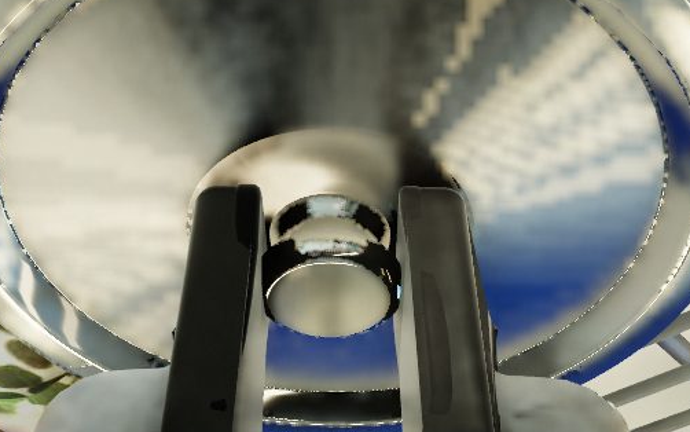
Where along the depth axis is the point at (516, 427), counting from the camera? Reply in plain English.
Somewhere near 0.090 metres.
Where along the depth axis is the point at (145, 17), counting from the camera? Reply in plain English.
Somewhere near 0.101 metres.
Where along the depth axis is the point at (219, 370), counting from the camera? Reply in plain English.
Somewhere near 0.091 metres.
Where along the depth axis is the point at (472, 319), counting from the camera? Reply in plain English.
Somewhere near 0.096 metres.
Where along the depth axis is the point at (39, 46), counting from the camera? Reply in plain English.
Somewhere near 0.105 metres.
